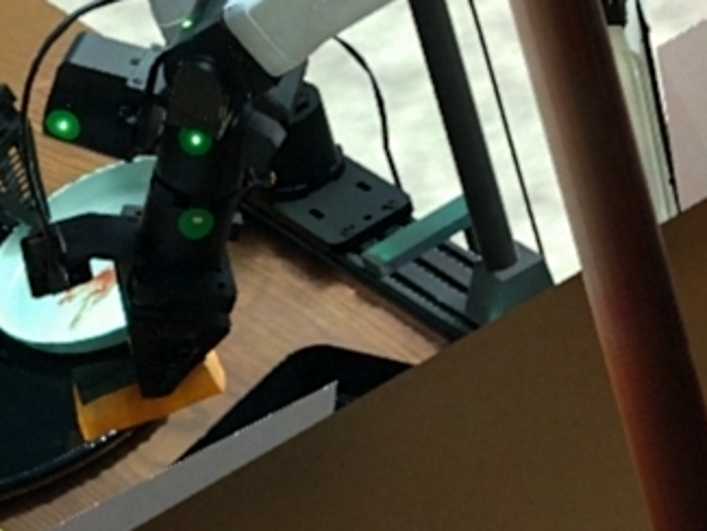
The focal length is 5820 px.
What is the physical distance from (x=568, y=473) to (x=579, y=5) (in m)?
0.27

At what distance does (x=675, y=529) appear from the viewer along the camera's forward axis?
9.366 ft

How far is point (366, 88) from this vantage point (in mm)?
5638

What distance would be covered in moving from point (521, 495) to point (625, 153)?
195 millimetres

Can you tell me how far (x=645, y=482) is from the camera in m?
2.85

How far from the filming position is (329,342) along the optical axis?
3.92 metres

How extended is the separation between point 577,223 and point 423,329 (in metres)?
1.15

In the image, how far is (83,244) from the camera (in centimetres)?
365.7

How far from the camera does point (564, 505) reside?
2854mm

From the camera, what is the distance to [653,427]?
2.82 meters

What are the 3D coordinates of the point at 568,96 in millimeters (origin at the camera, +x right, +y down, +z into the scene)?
(100, -79, 2717)

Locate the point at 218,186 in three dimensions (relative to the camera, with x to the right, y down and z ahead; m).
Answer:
(-0.084, -0.050, 3.628)

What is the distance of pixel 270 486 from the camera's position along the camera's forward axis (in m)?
2.75

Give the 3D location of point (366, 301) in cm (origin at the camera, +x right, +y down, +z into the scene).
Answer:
(0.9, 2.4, 395.1)

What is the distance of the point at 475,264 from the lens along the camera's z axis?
3.86 meters

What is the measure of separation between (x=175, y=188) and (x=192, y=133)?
0.04m
